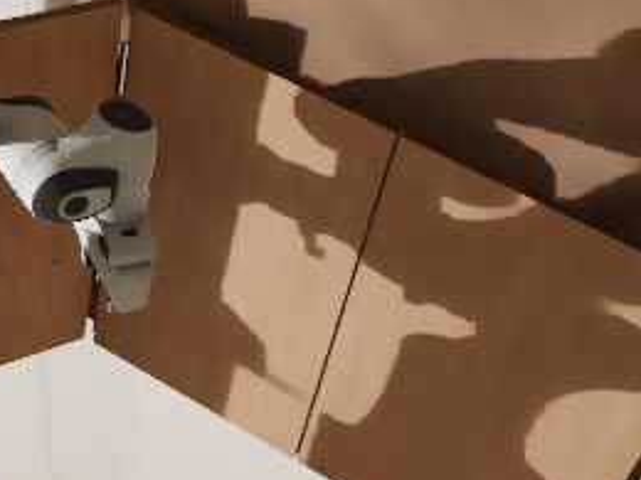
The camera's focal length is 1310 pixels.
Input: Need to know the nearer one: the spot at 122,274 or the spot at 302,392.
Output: The spot at 122,274
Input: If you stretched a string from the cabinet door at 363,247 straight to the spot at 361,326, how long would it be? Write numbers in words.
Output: Thirteen centimetres
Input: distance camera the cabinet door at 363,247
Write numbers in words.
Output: One hundred eighty-one centimetres
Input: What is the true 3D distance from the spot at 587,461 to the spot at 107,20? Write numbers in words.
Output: Eighty-eight centimetres
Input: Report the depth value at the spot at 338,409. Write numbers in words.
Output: Two hundred centimetres
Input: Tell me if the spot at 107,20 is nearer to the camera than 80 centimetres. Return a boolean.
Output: False
